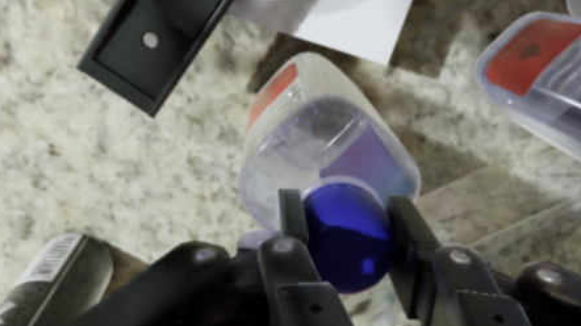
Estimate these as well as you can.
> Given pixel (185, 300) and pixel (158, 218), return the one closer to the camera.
pixel (185, 300)
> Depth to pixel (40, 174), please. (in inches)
13.5 inches
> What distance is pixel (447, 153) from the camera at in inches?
14.0 inches
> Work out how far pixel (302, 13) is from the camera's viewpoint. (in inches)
9.9 inches
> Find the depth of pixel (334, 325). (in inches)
3.6 inches
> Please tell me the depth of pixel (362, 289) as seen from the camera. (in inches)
6.1 inches
